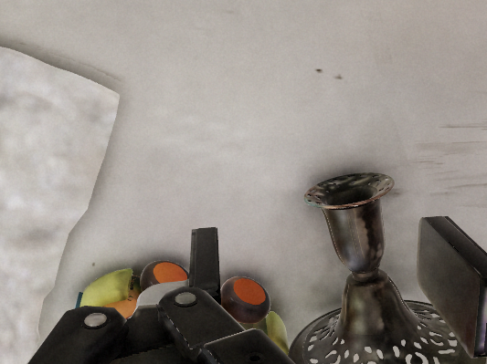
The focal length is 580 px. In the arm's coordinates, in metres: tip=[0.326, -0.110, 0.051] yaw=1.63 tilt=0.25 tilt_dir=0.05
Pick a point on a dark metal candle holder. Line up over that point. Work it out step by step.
Dark metal candle holder: at (373, 324)
Spot straight below the gripper: (271, 92)
Offset right in the picture ≈ 0.041 m
Offset up in the picture ≈ -0.096 m
Picture right, in the arm's axes = (cos(yaw), sin(yaw)) = (cos(1.63), sin(1.63)) = (-0.059, 0.998)
Picture up, in the arm's axes = (-sin(yaw), cos(yaw)) = (-0.998, -0.059)
Move = offset right · picture right + offset up · picture up = 0.041 · (-0.059, 0.998) + (-0.096) · (-0.998, -0.059) = (0.093, 0.047) m
New position = tip + move = (0.326, -0.110) + (0.093, 0.047) = (0.419, -0.063) m
Distance to move = √(0.093² + 0.047²) = 0.104 m
Lined up to begin with (within 0.02 m)? 0.104 ≥ 0.02, so no
